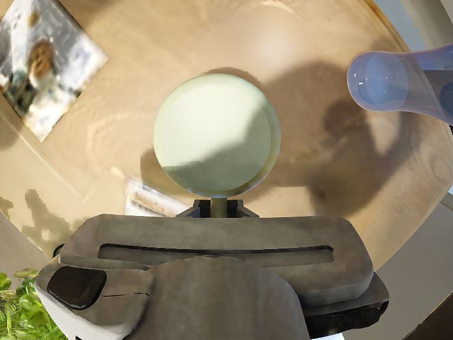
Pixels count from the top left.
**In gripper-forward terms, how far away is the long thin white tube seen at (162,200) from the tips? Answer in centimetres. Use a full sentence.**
Moving straight along its axis, the tool tip reaches the level of the long thin white tube seen at (162,200) after 5.6 cm.

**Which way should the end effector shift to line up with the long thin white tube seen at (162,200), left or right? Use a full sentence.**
To bring the tool in line with the long thin white tube seen at (162,200), nudge it left.

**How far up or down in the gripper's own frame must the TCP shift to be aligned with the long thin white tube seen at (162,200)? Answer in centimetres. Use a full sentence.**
The up/down offset of the long thin white tube seen at (162,200) from the tool axis, in the gripper's own frame, is 2.5 cm down.

